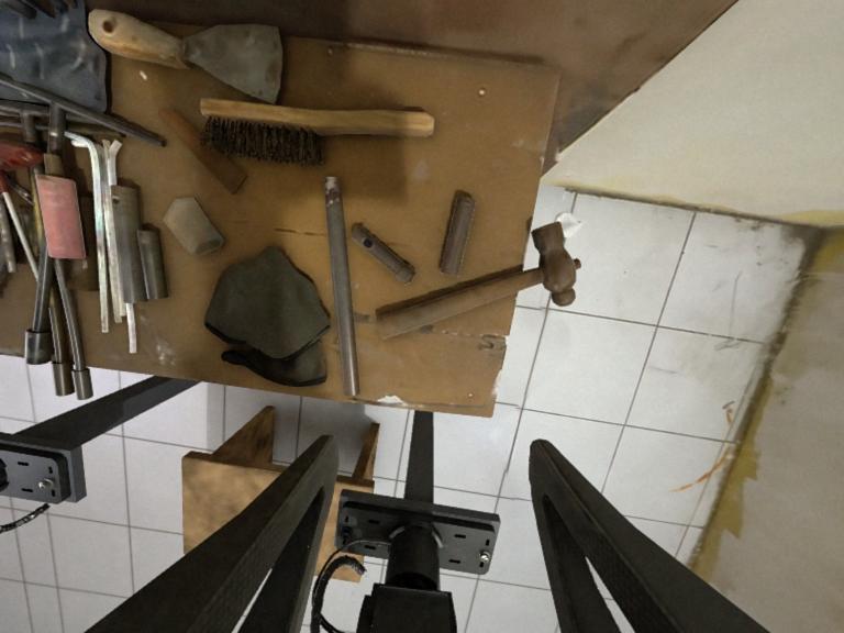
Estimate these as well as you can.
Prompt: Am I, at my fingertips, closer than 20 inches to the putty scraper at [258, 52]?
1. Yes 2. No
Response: 1. Yes

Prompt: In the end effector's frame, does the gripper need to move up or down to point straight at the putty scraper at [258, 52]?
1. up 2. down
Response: 1. up

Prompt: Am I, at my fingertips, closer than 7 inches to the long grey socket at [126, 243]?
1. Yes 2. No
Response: 2. No

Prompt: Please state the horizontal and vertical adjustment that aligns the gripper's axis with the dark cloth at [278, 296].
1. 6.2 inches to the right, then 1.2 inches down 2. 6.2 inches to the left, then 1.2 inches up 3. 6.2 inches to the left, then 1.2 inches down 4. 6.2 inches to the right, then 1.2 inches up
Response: 3. 6.2 inches to the left, then 1.2 inches down

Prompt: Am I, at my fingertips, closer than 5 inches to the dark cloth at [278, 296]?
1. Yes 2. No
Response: 2. No

